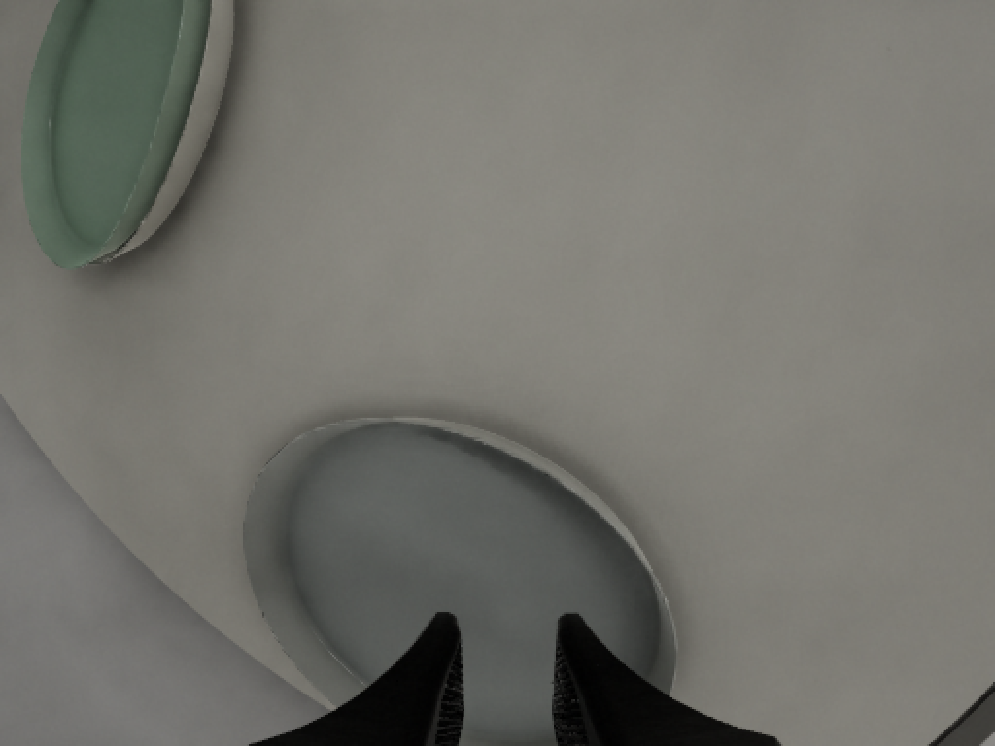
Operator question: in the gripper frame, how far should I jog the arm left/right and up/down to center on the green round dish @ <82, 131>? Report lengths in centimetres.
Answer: left by 22.8, up by 18.8
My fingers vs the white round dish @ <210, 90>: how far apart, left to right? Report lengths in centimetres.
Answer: left by 11.6
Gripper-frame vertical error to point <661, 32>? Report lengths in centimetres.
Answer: up by 16.3
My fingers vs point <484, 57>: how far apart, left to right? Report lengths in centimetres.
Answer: left by 0.6
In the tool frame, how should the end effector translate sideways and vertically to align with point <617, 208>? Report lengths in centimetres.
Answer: right by 3.2, up by 10.9
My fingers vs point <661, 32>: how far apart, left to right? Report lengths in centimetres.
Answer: right by 4.6
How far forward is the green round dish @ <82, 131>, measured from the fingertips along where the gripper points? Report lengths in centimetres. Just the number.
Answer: 9.9
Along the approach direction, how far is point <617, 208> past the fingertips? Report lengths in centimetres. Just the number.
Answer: 4.0
